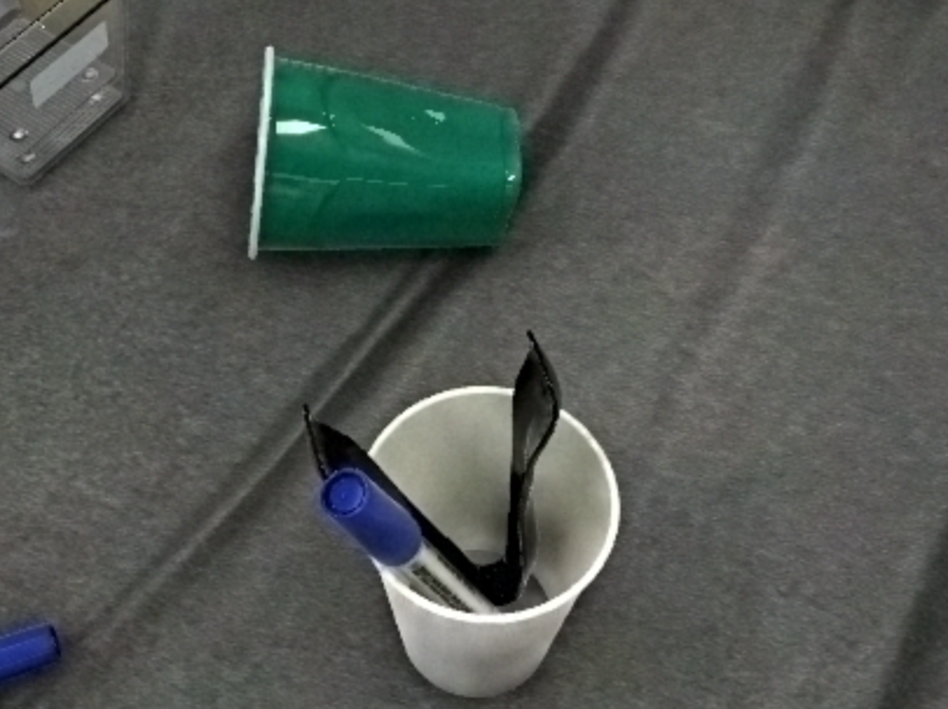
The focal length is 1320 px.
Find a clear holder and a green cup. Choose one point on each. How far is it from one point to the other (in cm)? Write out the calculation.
Clear holder: at (31, 113), depth ~ 63.8 cm
Green cup: at (389, 181), depth ~ 58.9 cm
Gap across the image ~ 17.7 cm
Depth gap = 63.8 - 58.9 = 4.9 cm
Distance = sqrt(gap across the image**2 + depth gap**2) = sqrt(17.7**2 + 4.9**2) = 18.4 cm
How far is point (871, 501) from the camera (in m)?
0.564
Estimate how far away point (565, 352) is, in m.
0.613
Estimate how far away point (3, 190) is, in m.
0.677
